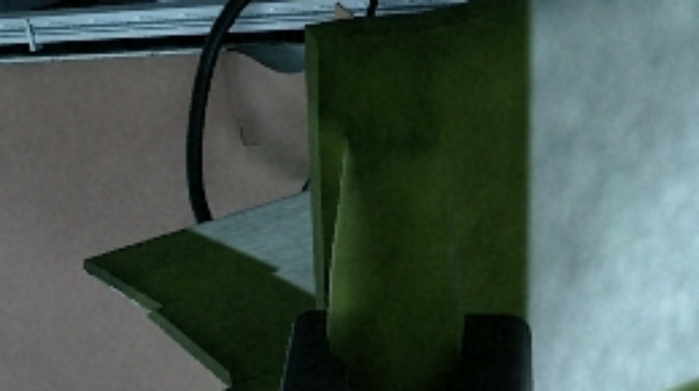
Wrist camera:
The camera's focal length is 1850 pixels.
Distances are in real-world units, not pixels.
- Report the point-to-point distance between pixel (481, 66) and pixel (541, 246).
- They're about 1.2 inches apart.
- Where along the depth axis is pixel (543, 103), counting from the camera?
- That's 8.2 inches.
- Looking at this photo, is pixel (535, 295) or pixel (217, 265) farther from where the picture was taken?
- The farther one is pixel (217, 265).
